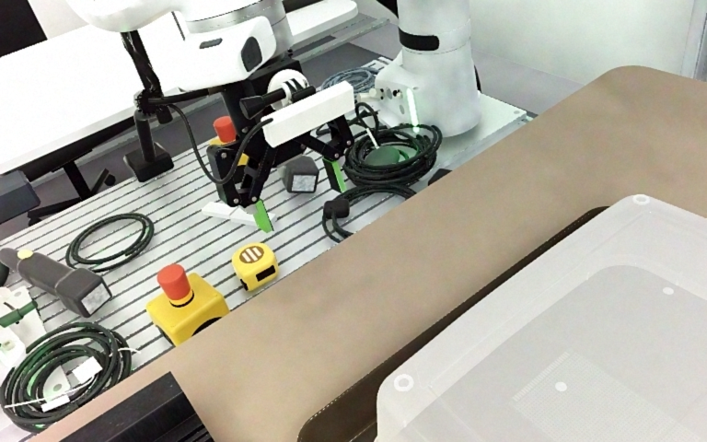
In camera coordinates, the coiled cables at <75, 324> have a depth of 0.775 meters.
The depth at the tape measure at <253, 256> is 0.827 meters.
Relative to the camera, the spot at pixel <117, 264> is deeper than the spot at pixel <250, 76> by 0.377 meters.
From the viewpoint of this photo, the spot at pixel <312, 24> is 1.319 meters away.
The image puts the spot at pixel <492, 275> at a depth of 0.593 meters.
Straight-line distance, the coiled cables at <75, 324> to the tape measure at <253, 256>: 0.243 meters.
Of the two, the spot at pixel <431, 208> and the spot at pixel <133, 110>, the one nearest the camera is the spot at pixel <431, 208>.
